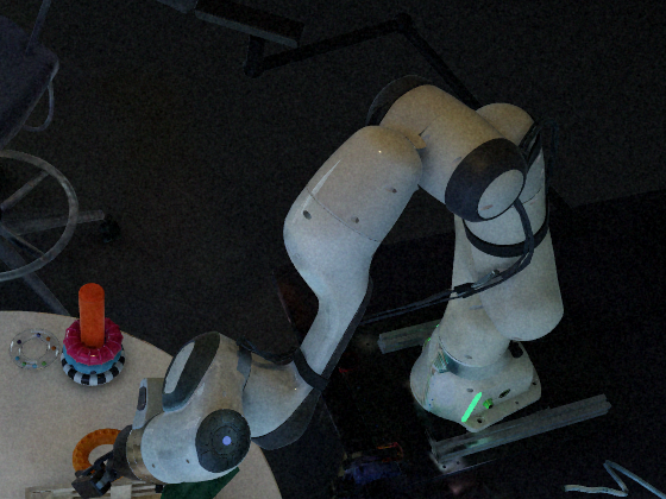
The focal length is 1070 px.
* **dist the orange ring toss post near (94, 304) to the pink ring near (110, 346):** 0.1 metres.
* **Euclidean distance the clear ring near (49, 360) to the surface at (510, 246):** 0.8 metres.
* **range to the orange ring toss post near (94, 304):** 1.6 metres.
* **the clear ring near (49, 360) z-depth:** 1.8 metres.
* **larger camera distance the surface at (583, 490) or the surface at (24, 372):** The surface at (24, 372).
